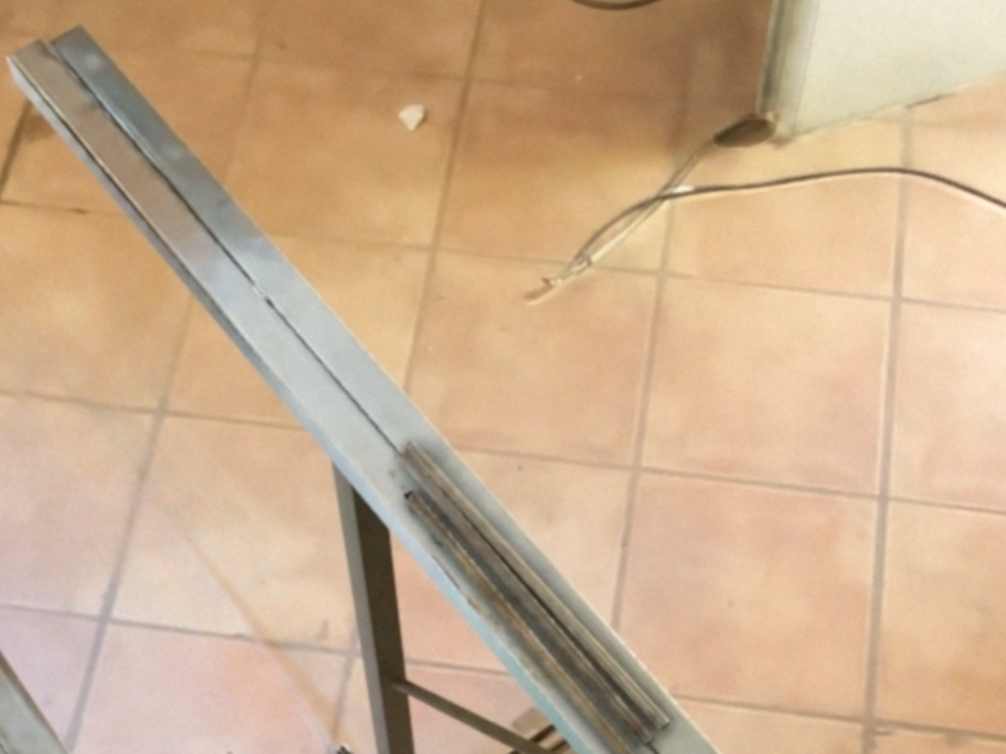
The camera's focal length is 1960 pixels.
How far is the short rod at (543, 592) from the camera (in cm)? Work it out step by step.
Real size ≈ 27.5 cm
Edge pixels: (407, 442), (666, 727)
Size in the image = √((666 - 407)² + (727 - 442)²) = 385 px
Distance from the camera = focal length × real size / size in the image = 1960 × 27.5 / 385 = 140.0 cm
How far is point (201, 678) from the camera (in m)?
2.343
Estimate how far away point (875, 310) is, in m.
2.574
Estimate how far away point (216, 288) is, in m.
1.461
